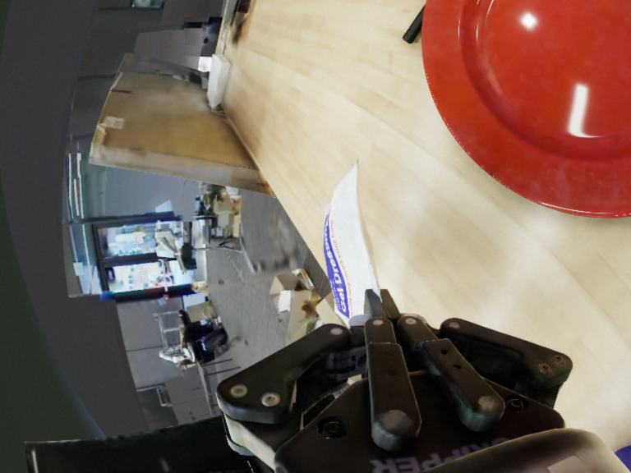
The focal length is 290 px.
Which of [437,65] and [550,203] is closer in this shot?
[550,203]

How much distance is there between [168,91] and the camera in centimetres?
86.2

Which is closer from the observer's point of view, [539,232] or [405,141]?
[539,232]

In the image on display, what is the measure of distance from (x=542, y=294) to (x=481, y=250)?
6.5 cm

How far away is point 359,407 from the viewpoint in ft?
0.24

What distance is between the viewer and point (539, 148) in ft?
0.51

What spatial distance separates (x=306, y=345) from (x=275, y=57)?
58.1 centimetres

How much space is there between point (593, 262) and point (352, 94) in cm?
31.6

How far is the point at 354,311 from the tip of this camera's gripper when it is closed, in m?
0.04

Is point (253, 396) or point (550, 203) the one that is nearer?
point (253, 396)

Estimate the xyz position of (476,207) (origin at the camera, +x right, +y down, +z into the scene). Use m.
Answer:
(0.135, -0.024, 0.219)

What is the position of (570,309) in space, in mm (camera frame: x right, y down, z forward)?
(185, 53, 151)

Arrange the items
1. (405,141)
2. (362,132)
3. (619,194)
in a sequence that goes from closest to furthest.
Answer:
(619,194)
(405,141)
(362,132)

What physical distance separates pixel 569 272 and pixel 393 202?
0.621ft

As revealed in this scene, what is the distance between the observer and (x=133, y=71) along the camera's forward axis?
2.953 ft

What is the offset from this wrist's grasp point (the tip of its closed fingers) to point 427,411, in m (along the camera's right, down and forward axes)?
(-0.002, 0.010, -0.094)

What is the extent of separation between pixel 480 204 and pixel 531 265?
0.218 ft

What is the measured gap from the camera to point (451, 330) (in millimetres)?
106

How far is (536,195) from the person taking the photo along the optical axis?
0.502 feet

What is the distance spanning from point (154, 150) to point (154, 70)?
0.90 meters

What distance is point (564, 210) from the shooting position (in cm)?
13.6

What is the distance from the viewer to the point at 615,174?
0.351ft

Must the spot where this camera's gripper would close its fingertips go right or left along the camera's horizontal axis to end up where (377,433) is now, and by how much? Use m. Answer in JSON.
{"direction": "left", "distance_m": 0.019}

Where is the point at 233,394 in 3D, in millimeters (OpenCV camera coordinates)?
(-23, 45, 73)

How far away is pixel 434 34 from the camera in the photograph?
199 millimetres

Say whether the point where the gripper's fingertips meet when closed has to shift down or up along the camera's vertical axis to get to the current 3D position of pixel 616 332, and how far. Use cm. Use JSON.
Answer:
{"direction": "down", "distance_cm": 2.7}

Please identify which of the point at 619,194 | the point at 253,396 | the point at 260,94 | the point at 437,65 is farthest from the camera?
the point at 260,94
